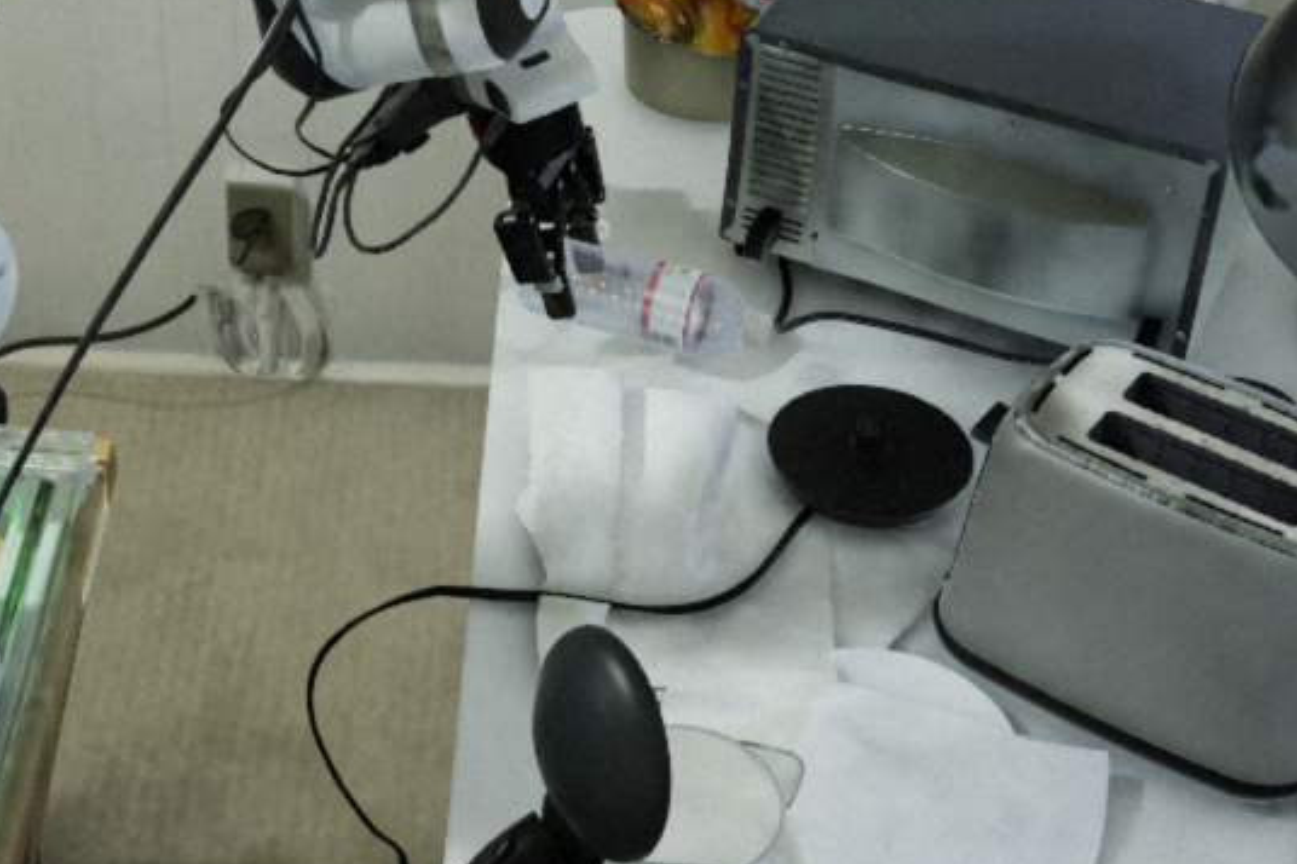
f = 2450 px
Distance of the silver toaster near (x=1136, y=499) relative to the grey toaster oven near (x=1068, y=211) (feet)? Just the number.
1.2

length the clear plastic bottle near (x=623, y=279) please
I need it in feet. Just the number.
0.4

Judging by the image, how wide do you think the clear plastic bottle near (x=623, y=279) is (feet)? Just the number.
0.2

